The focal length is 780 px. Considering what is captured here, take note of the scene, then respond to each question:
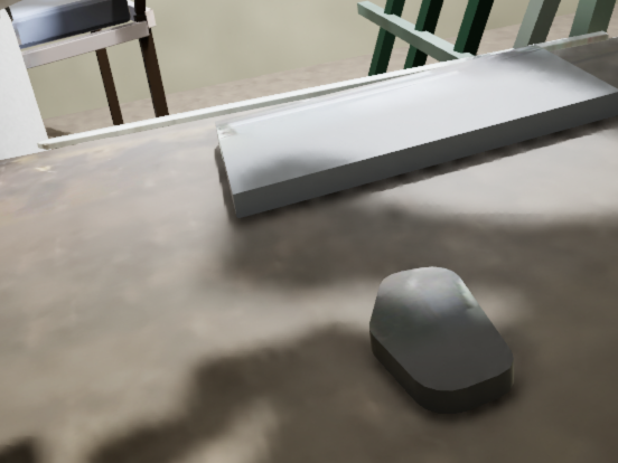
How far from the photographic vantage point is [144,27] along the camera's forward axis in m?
1.80

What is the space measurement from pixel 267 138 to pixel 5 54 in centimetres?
65.4

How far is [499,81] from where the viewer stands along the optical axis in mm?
343

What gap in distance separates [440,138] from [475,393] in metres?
0.14

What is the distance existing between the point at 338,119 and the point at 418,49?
168.7 cm

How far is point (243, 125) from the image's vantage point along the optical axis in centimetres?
33.5

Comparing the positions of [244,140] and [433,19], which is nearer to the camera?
[244,140]

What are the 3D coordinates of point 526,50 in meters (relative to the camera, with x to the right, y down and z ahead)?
(0.099, -0.083, 0.374)

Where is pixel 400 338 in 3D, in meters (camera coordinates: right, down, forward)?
(0.022, 0.026, 0.196)

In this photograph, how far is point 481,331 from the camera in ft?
0.64

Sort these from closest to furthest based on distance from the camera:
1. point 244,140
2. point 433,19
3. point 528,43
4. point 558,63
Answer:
1. point 244,140
2. point 558,63
3. point 528,43
4. point 433,19

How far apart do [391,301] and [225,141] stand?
5.35 inches

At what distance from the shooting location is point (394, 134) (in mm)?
305

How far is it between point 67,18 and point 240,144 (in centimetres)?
155.1

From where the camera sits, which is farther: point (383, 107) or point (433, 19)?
point (433, 19)

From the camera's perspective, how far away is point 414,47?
6.409 ft

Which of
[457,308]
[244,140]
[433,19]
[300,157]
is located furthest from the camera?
[433,19]

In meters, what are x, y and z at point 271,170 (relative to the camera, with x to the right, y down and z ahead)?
(-0.014, -0.023, 0.289)

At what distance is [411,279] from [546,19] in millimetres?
1327

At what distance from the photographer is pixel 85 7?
1720mm

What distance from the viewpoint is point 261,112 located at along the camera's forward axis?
1.139ft

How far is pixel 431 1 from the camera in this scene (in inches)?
74.24

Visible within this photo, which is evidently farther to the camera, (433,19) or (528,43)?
(433,19)
